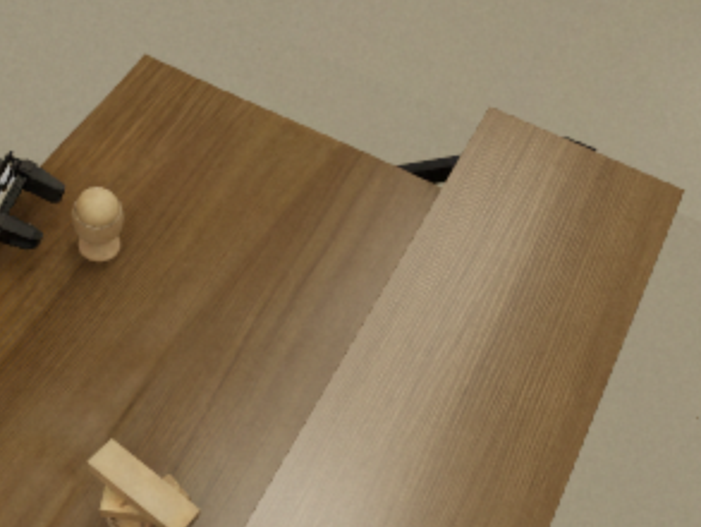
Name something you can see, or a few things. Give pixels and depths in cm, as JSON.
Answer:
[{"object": "rectangular block", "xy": [187, 513], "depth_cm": 80.6}]

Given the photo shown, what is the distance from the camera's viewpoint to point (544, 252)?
96.7 cm

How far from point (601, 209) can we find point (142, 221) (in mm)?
452

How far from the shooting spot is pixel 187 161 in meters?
1.142

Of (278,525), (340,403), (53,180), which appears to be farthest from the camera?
(53,180)

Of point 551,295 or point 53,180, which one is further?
point 53,180

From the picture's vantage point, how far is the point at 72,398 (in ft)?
3.108

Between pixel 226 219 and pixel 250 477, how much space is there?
296mm

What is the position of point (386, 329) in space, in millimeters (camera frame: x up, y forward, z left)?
(-55, 888, -30)

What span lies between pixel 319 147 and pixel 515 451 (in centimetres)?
47.3

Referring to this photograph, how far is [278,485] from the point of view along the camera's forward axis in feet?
2.579

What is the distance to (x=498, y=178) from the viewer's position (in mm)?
1013

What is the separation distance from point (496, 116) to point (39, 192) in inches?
18.05

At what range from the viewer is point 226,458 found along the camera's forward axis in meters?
0.937

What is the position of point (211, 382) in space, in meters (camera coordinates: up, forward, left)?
(-0.111, 0.982, 0.130)

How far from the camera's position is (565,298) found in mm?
939

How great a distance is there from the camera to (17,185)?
1026 mm

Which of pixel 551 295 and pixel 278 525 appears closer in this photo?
pixel 278 525
